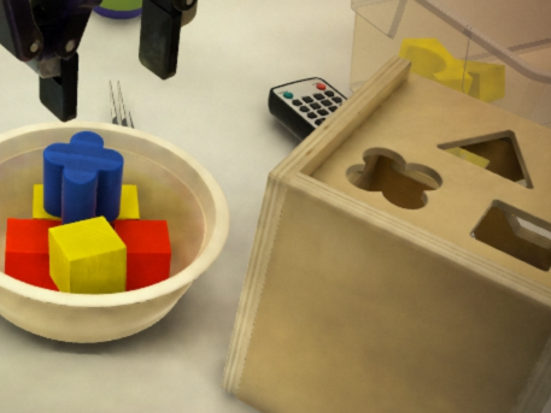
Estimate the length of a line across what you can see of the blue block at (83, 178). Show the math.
Physical size ≈ 4.3 cm
Edges: (43, 178), (122, 178)
Apparent size = 122 − 43 = 79 px
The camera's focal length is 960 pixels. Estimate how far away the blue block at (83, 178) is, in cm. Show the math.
Depth = focal length × physical size / apparent size = 960 × 4.3 / 79 = 52.3 cm
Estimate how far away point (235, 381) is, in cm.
49.1
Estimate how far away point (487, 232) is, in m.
0.518
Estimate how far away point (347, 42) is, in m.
0.812
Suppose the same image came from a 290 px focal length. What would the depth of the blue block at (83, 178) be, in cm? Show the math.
Depth = focal length × physical size / apparent size = 290 × 4.3 / 79 = 15.8 cm
